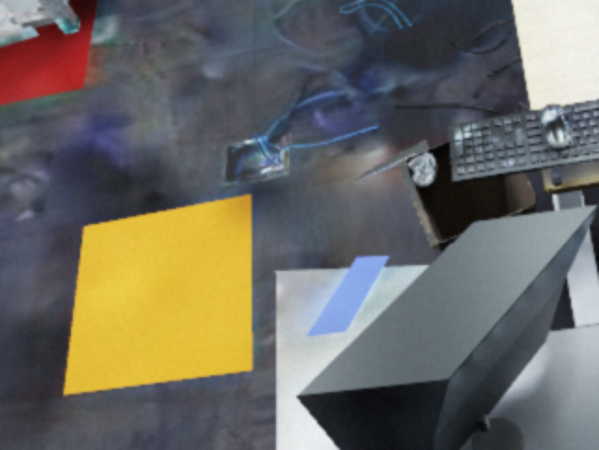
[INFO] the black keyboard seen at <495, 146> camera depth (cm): 179
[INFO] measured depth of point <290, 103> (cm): 311
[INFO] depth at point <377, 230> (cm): 277
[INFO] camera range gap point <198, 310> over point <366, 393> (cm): 167
